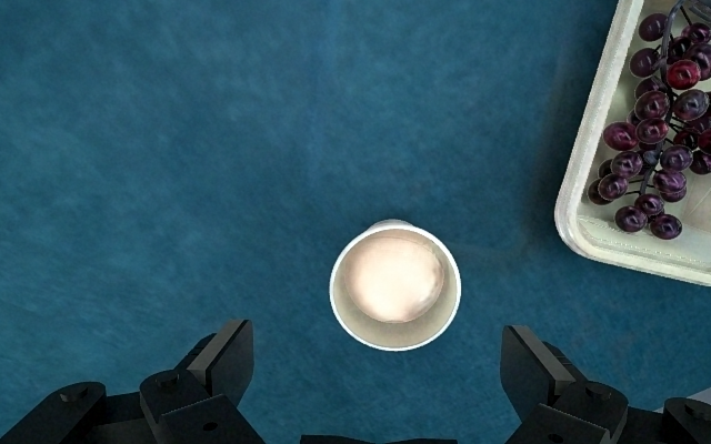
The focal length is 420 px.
> Depth to pixel <534, 147>, please. I need it in mm. Just the number.
295
> From the camera, how far is the white paper cup located at <364, 331>, in mm? Just the number.
250
> Give the 3D distance separating the white paper cup located at <364, 331> and pixel <464, 22>. I need it in mm. Just the number.
213
> What distance separates pixel <92, 159> from the camera, in mm? Just the number.
319
